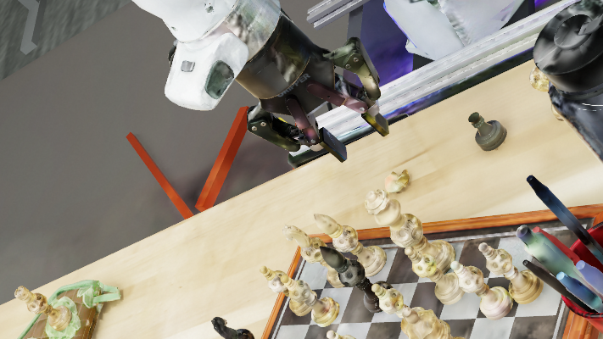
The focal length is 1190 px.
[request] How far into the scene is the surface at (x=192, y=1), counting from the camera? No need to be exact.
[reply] Seen from the camera, the surface at (x=192, y=1) lies at a depth of 40 inches.
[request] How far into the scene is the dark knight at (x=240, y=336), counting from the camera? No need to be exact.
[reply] Seen from the camera, the dark knight at (x=240, y=336) lies at a depth of 43 inches.
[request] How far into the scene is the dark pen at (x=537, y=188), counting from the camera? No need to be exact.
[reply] Seen from the camera, the dark pen at (x=537, y=188) lies at a depth of 33 inches.
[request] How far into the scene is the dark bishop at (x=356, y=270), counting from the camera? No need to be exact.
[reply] Seen from the camera, the dark bishop at (x=356, y=270) lies at a depth of 42 inches.
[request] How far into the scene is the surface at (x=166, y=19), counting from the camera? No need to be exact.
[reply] Seen from the camera, the surface at (x=166, y=19) lies at a depth of 40 inches.
